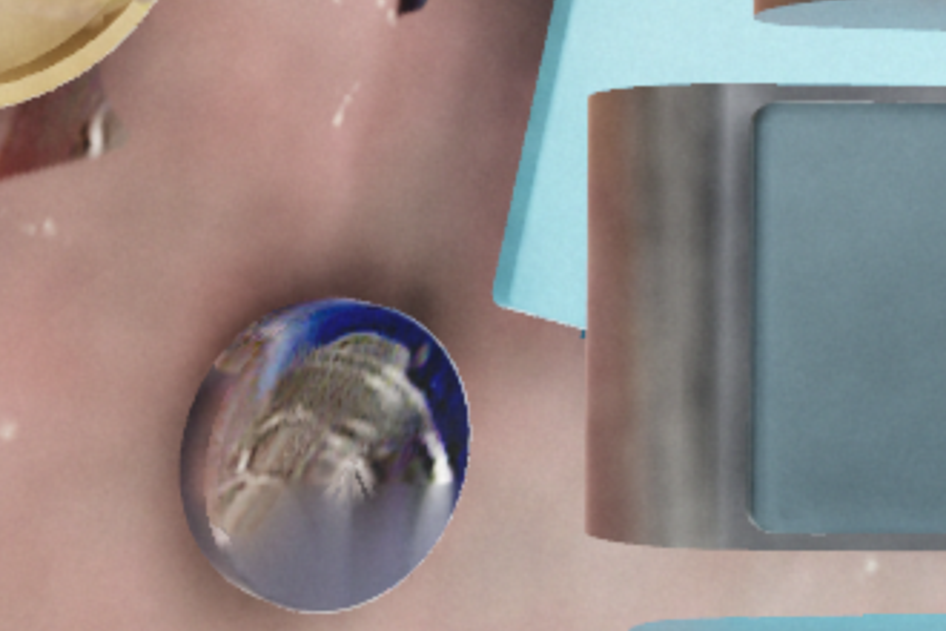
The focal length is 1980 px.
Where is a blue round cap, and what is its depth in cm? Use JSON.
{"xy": [316, 486], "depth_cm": 20.1}
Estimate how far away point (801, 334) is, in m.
0.10
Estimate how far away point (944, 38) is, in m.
0.21
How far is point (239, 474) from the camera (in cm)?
19.5
